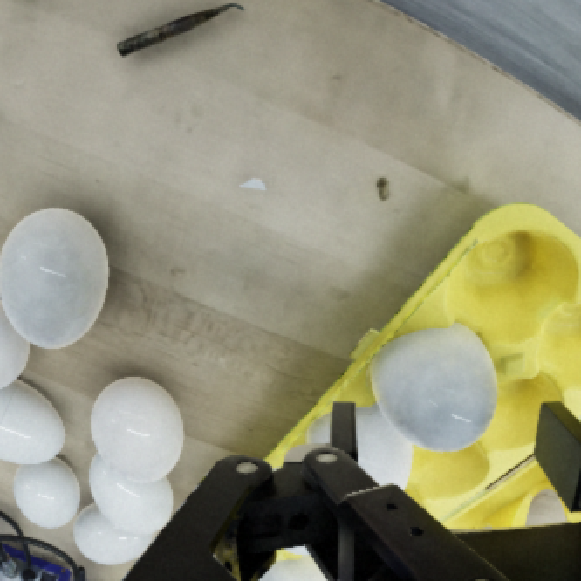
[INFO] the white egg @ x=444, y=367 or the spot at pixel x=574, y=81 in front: white egg @ x=444, y=367
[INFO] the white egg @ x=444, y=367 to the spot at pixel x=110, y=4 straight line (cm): 16.5
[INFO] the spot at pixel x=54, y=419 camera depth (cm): 25.2
